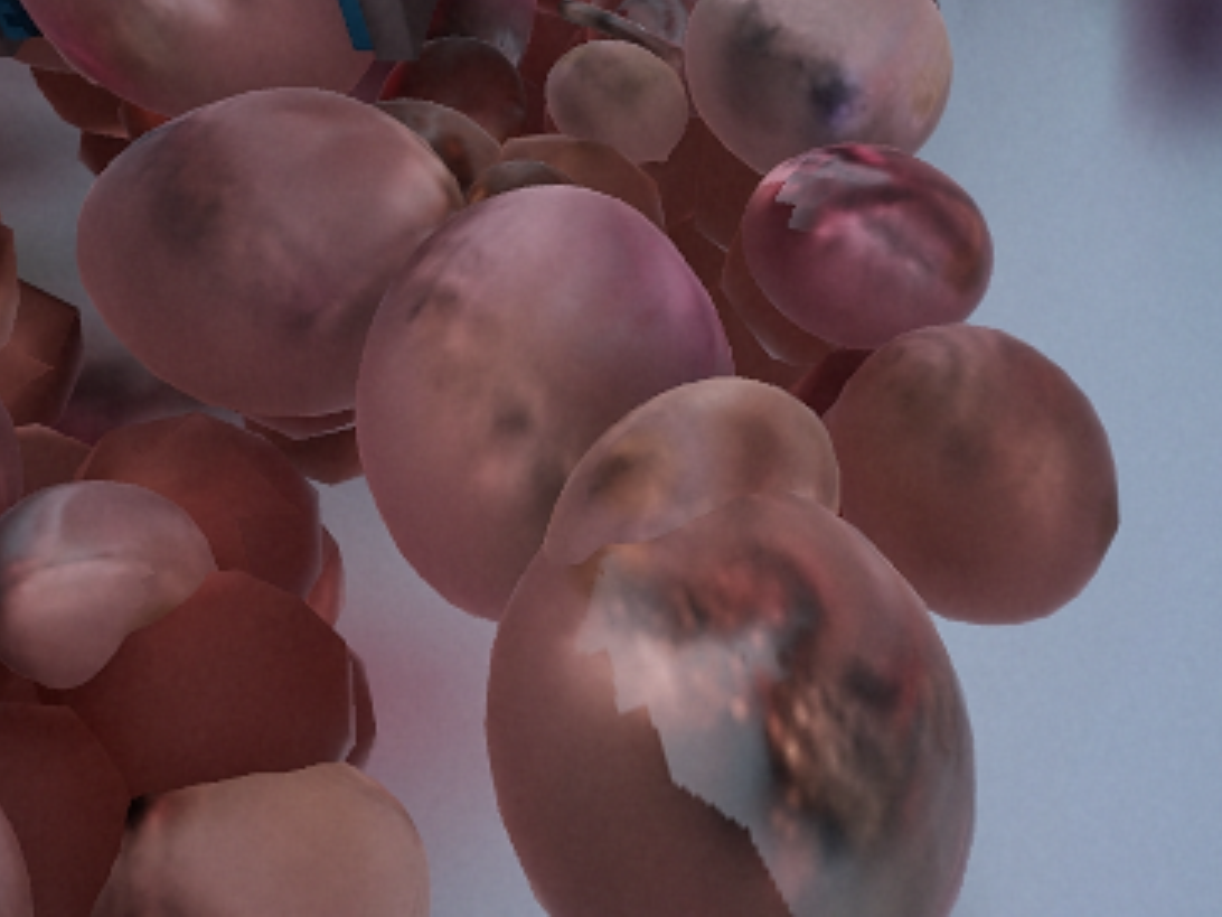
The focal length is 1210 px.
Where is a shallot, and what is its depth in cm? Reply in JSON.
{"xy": [317, 183], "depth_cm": 13.7}
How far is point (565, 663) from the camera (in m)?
0.090
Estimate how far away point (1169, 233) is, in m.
0.135
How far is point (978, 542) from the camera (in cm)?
11.1
